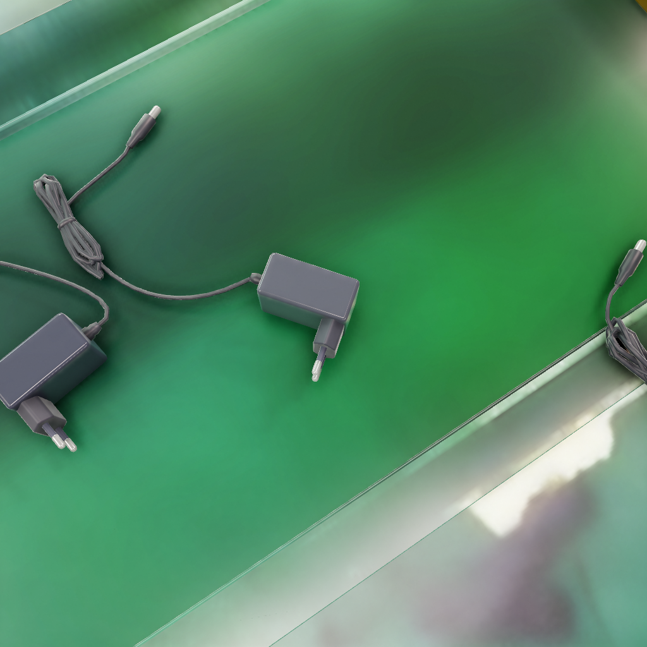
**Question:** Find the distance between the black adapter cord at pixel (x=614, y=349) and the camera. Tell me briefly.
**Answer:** Maybe 398 mm.

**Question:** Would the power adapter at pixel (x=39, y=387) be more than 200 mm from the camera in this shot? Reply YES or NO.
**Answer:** YES.

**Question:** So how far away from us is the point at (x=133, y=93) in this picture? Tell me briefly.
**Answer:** Around 455 mm.

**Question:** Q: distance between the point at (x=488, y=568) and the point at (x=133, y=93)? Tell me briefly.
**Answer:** roughly 378 mm

